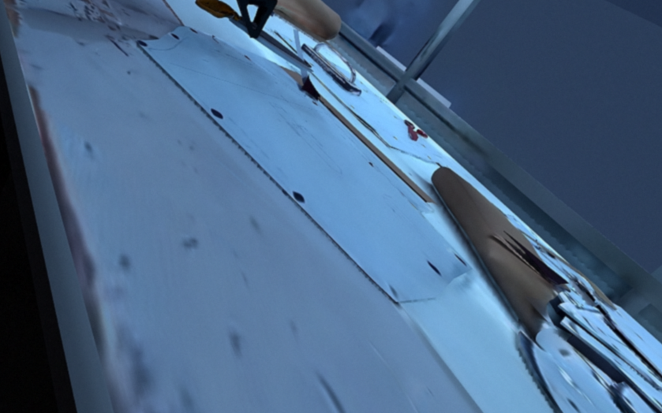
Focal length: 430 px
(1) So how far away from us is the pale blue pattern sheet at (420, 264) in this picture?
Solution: Roughly 22.8 in from the viewpoint.
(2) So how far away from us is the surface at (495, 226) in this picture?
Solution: Roughly 33.6 in from the viewpoint.
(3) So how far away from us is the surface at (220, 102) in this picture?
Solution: Roughly 22.7 in from the viewpoint.
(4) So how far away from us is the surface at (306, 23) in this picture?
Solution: Roughly 79.2 in from the viewpoint.
